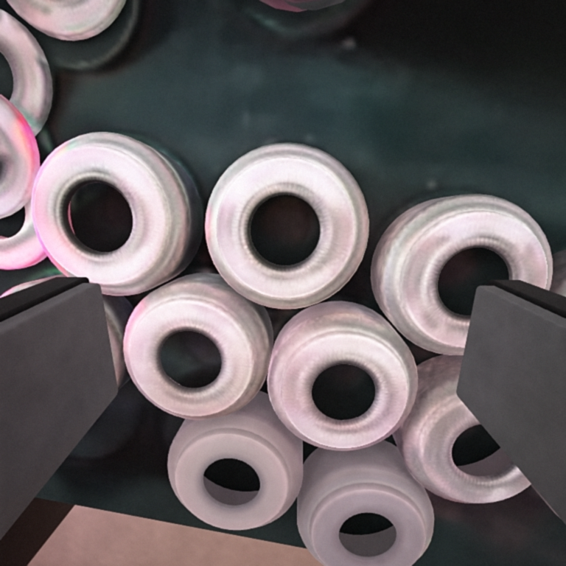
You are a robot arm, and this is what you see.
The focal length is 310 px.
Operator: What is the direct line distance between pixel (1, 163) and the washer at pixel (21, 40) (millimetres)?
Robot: Roughly 53 mm.
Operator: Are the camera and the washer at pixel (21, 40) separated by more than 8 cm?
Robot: yes
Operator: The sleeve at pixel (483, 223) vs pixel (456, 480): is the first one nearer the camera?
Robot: yes
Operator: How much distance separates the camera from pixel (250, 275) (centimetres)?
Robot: Roughly 13 cm from the viewpoint.
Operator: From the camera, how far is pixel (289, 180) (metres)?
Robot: About 0.12 m from the camera.
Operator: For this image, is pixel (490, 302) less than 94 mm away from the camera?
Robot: yes
